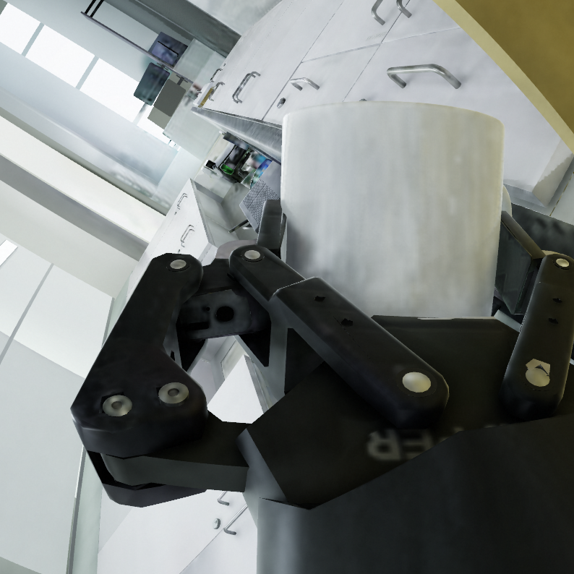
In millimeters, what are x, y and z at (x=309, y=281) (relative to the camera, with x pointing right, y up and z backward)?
(5, 1, -101)

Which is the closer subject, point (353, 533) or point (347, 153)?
point (353, 533)

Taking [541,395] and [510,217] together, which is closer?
[541,395]

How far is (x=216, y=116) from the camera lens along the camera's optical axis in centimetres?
164.4

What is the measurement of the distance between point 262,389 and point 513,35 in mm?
976

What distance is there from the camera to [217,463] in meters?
0.075

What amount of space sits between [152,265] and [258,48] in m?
1.926

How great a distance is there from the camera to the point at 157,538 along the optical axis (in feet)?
3.482

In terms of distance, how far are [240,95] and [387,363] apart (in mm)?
1518

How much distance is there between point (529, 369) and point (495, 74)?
0.330 m

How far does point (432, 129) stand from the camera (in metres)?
0.114

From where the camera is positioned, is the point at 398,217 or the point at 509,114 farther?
the point at 509,114

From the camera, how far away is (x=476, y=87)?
335mm

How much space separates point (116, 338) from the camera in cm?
8.9

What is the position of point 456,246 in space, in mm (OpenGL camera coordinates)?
(47, 10, -122)

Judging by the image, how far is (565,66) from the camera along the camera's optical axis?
6.57 inches

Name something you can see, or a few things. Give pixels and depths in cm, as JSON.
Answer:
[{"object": "cabinet door", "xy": [288, 54], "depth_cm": 108.8}]

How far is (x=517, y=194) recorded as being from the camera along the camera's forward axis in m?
0.270
